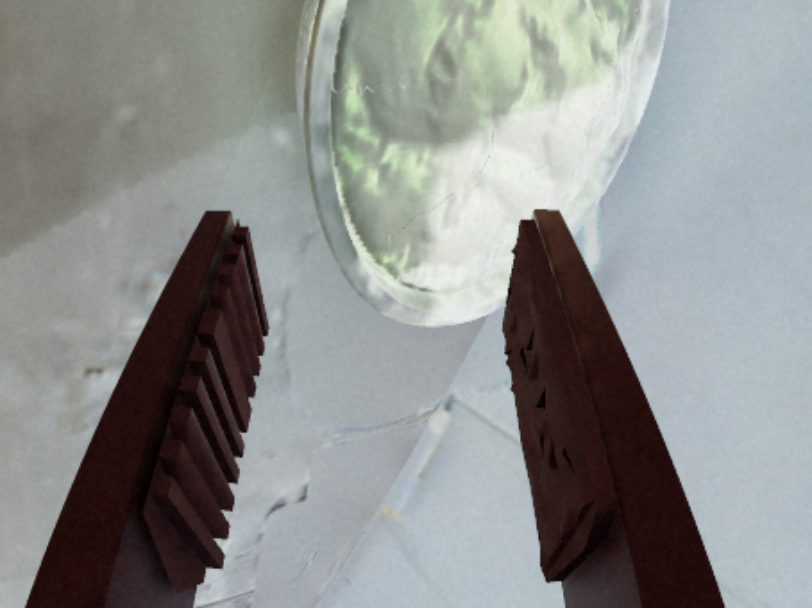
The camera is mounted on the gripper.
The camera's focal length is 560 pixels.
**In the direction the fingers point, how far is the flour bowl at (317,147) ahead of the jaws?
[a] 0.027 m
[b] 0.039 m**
a

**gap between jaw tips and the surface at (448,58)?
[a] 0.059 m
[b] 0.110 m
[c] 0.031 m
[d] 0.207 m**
a

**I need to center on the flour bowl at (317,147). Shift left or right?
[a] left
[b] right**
a

